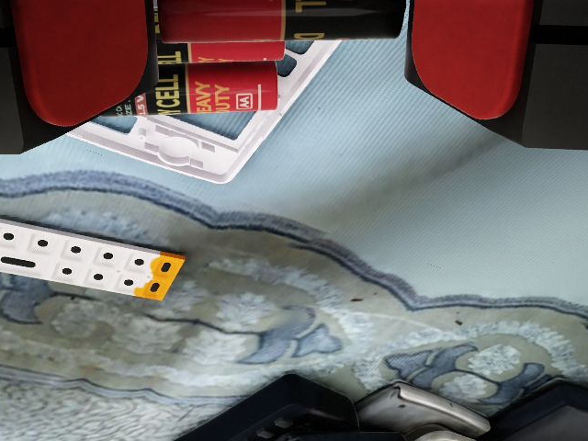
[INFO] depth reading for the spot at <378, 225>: 281 mm.
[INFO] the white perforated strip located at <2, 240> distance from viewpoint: 261 mm.
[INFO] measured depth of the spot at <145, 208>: 261 mm.
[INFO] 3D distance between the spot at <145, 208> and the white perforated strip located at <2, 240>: 49 mm.
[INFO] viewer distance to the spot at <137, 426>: 374 mm.
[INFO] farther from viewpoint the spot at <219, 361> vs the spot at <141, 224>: The spot at <219, 361>.
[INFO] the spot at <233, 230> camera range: 274 mm.
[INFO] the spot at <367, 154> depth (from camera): 254 mm.
